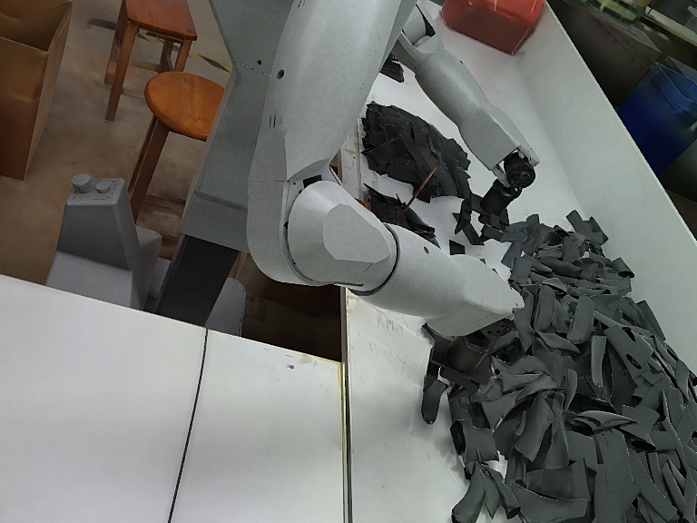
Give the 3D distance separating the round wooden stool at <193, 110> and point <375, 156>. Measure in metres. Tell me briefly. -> I get 0.5 m.
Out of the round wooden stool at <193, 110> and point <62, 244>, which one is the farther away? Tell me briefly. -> I think the round wooden stool at <193, 110>.
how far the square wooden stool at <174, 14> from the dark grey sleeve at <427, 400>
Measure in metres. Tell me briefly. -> Close to 1.8 m.
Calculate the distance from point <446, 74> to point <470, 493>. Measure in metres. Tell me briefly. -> ~0.9 m
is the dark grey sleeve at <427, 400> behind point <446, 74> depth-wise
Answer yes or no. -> No.
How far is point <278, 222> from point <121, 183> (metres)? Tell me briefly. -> 0.8 m
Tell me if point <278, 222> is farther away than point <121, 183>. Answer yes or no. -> No.
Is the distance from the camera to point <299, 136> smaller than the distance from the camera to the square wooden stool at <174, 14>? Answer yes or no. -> Yes.
